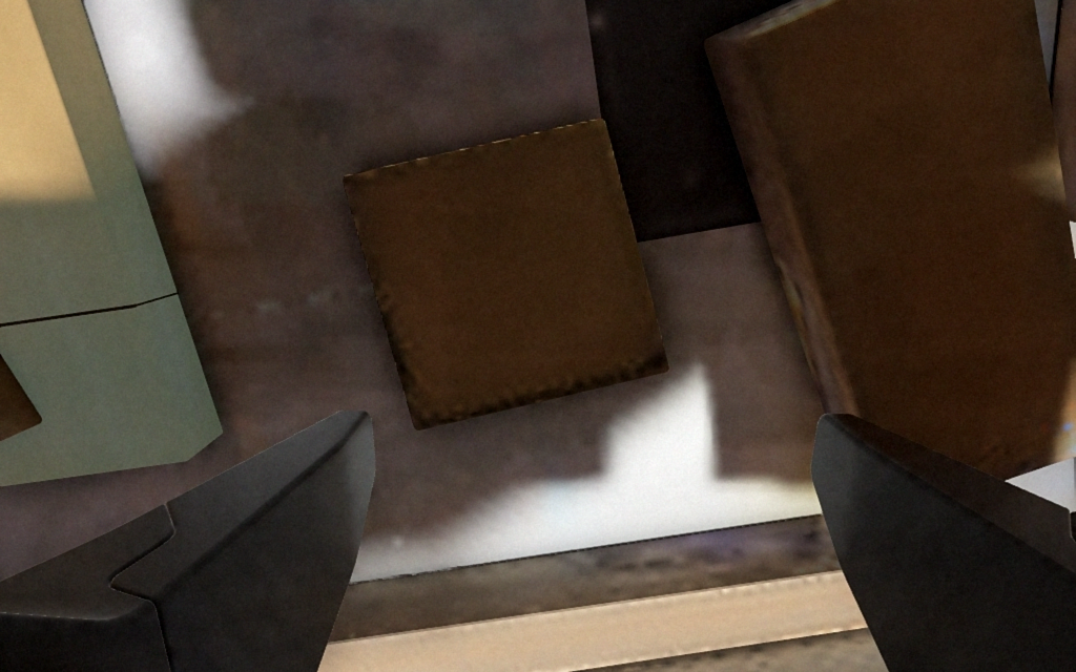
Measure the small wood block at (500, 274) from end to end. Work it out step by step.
Physical size: about 4.5 cm
Endpoints: (378, 305), (636, 241)
Apparent size = sqrt((636 - 378)^2 + (305 - 241)^2) = 266 px
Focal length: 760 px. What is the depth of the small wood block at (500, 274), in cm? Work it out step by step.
Depth = focal length * physical size / apparent size = 760 * 4.5 / 266 = 12.9 cm
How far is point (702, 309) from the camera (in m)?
0.147
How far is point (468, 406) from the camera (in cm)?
13.4
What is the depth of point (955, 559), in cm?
7.6
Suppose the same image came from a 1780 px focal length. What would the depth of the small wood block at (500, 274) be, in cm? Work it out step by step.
Depth = focal length * physical size / apparent size = 1780 * 4.5 / 266 = 30.1 cm
